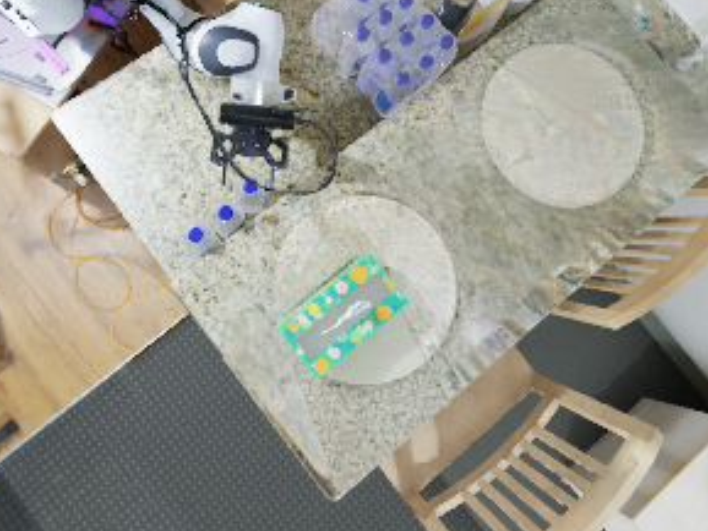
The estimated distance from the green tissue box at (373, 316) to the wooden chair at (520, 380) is 67 centimetres.
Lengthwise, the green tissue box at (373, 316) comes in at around 22 centimetres.
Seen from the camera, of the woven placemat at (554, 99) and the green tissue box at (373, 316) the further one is the woven placemat.
